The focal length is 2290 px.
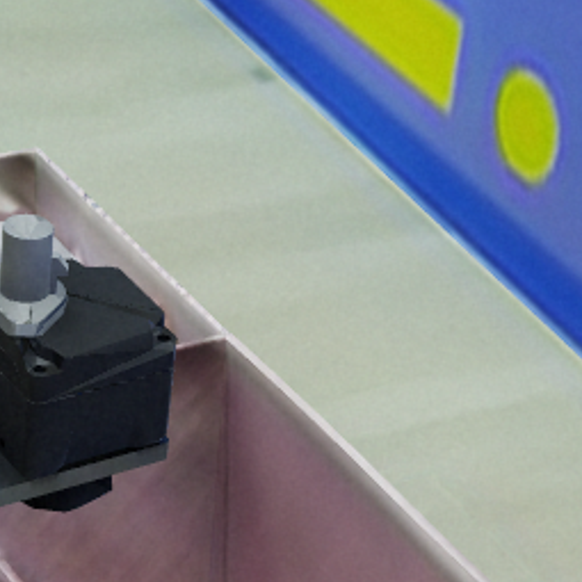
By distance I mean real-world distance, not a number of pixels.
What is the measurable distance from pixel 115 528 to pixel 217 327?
0.053 metres

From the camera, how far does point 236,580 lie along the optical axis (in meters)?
0.538

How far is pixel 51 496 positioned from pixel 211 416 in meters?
0.179

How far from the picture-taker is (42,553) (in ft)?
1.699

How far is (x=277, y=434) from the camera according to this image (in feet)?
1.659

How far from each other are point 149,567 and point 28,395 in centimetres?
21.6

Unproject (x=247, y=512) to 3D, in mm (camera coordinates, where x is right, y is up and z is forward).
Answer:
(-10, -51, 526)

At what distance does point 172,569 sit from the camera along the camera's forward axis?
54.3 centimetres

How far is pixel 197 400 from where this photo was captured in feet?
1.708

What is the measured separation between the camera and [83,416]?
334 mm

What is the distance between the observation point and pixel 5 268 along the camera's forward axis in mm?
332

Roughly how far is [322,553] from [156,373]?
169mm

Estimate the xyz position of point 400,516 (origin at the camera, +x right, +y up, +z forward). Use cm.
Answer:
(2.2, -4.6, 46.7)

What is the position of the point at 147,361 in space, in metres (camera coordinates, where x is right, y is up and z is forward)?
(-0.021, -0.010, 0.335)

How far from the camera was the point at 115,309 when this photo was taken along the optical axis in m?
0.341

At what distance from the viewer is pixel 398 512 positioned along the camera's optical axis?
0.467 m
